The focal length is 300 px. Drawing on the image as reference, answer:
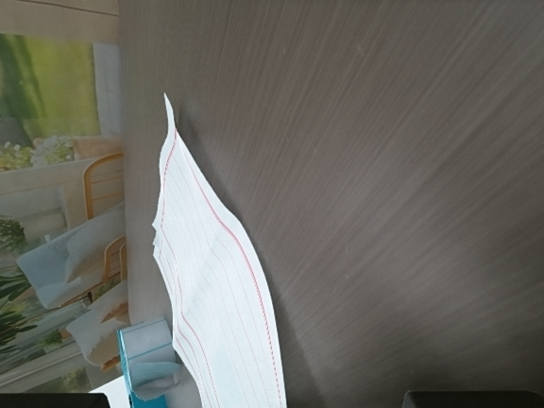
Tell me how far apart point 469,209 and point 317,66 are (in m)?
0.073

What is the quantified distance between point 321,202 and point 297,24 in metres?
0.071

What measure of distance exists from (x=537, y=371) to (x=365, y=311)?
50 millimetres

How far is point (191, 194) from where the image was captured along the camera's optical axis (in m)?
0.249

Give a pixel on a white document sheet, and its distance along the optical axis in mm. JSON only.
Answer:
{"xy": [206, 282], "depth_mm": 238}

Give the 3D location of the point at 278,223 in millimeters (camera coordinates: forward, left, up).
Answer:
(150, -3, -10)

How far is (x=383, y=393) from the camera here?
0.343 feet

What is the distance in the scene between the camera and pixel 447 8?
0.227ft

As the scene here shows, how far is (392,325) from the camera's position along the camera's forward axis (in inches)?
3.82

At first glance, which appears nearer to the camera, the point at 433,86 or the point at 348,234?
the point at 433,86

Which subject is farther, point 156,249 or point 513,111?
point 156,249

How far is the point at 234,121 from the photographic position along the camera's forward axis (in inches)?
6.90

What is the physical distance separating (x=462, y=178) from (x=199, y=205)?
18.9cm

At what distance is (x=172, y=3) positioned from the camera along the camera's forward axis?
0.238 m

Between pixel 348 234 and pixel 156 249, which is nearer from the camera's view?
pixel 348 234

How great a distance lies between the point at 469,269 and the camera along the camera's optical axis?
0.240ft

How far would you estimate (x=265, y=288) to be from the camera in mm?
162

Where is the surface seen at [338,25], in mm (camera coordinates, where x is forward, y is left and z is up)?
(99, -23, 60)
